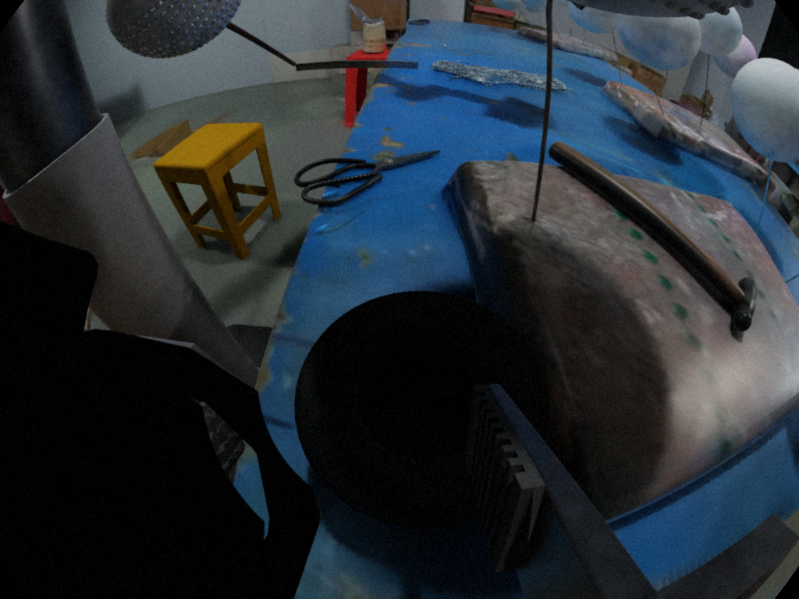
Q1. What is the up/down distance the TCP must travel in the tool frame to align with the hammer? (Unit: m) Answer in a sentence.
A1. The end-effector-frame vertical offset from the gripper line to the hammer comes out to 0.076 m up.

Q2. Should you shift left or right to be lined up with the hammer? Answer in a sentence.
A2. Aligning the TCP with the hammer requires a shift to the right.

Q3. Is the black scissors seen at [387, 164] less than 0.6 m from the gripper's fingertips?
A3. yes

Q4. Does the hand's line of travel pass the black cylinder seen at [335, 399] at a distance of 0.047 m or less?
A4. yes

